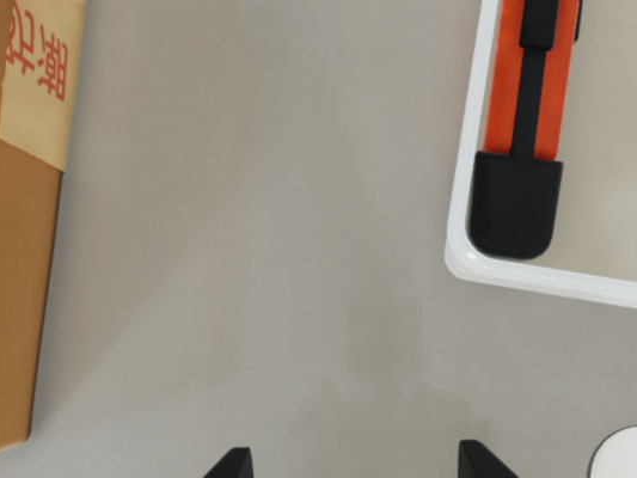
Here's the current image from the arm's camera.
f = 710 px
(1) How far away from the viewer does the surface at (575,1) sit? Answer in a sentence.
Solution: In camera coordinates, the surface at (575,1) has a depth of 18.5 centimeters.
(2) Checking: how far is the surface at (503,24) from my camera right now? Answer in a sentence.
Solution: The surface at (503,24) is at a depth of 18.7 centimeters.
(3) What's the straight distance from the surface at (42,36) over to the surface at (544,240)? Answer in a sentence.
Solution: The vector from the surface at (42,36) to the surface at (544,240) has a length of 13.9 centimeters.
